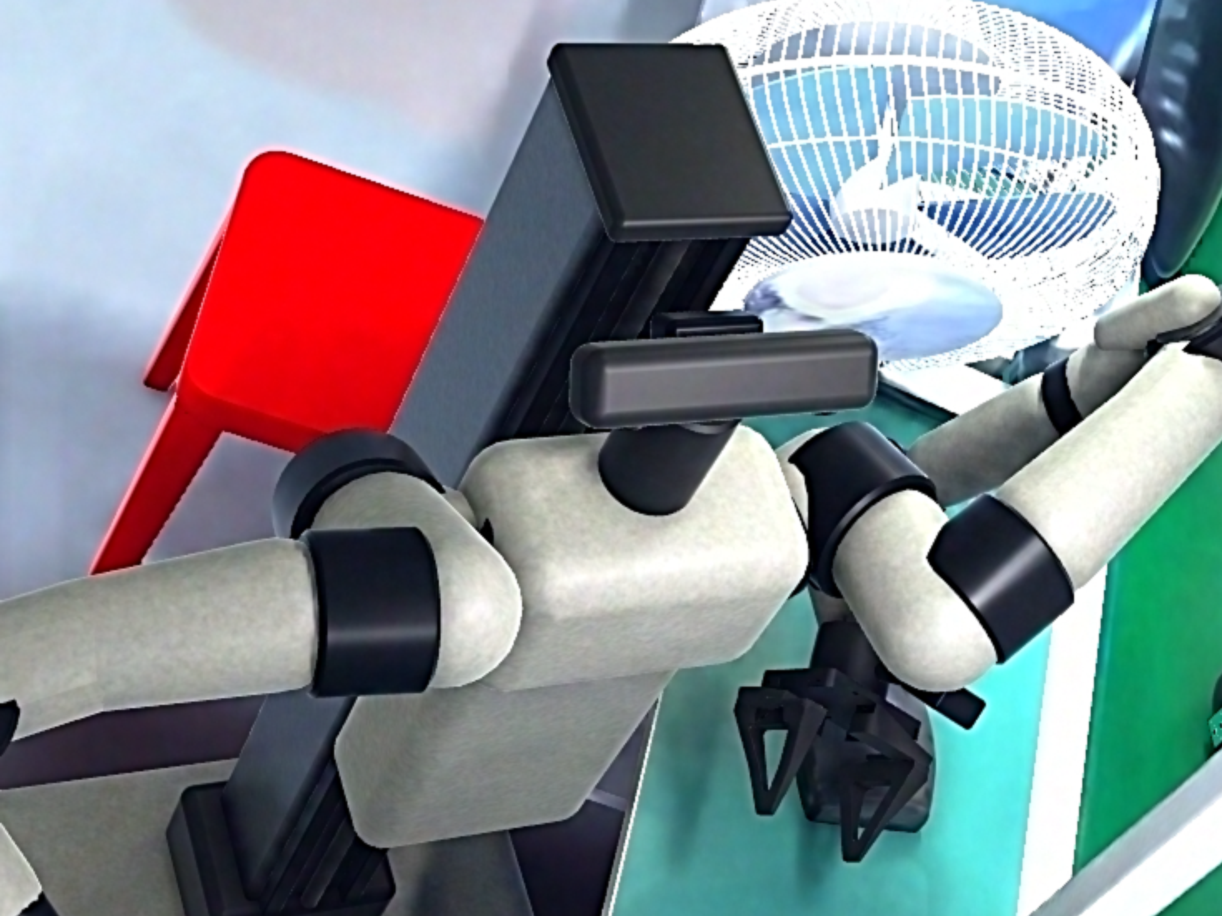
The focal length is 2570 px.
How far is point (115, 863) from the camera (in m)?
2.166
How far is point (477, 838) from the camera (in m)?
2.313
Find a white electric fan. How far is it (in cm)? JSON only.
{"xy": [820, 98], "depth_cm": 163.0}
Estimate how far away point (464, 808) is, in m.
1.729
